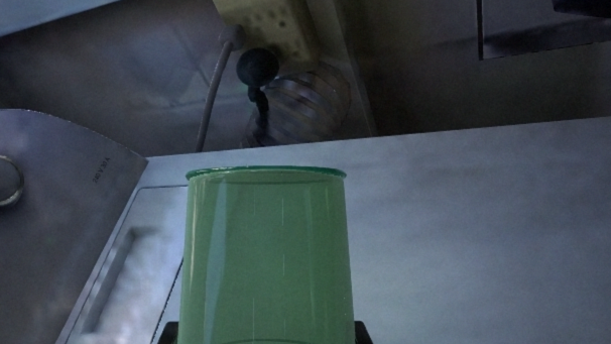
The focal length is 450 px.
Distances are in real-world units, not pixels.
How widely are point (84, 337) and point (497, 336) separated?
1.070 feet

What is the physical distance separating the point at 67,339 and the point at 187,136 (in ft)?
1.244

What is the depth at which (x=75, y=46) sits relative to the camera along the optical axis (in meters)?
0.589

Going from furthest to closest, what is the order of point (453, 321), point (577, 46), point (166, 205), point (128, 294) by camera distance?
point (577, 46) → point (166, 205) → point (128, 294) → point (453, 321)

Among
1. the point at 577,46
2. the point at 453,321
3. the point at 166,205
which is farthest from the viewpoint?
the point at 577,46

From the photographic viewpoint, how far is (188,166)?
475 millimetres

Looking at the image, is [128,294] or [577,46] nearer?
[128,294]

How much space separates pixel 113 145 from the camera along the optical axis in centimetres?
47.9

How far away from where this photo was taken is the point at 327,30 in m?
0.497

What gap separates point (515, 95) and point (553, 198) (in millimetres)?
261

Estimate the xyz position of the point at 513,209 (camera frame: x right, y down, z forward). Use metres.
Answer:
(0.145, 0.027, 0.334)

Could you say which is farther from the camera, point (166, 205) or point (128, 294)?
point (166, 205)

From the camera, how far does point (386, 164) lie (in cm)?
39.4

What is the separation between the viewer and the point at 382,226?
14.06 inches

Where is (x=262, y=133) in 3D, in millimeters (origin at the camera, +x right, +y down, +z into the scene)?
(-50, -42, 512)

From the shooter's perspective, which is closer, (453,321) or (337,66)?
(453,321)

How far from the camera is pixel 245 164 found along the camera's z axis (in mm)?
448

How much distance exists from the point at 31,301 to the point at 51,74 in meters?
0.390

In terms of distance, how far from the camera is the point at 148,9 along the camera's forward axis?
52.4cm

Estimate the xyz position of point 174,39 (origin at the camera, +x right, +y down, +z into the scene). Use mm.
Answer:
(-161, -160, 552)

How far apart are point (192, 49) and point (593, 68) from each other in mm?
445

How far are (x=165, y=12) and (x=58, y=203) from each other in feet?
0.821

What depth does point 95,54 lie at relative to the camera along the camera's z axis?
594mm
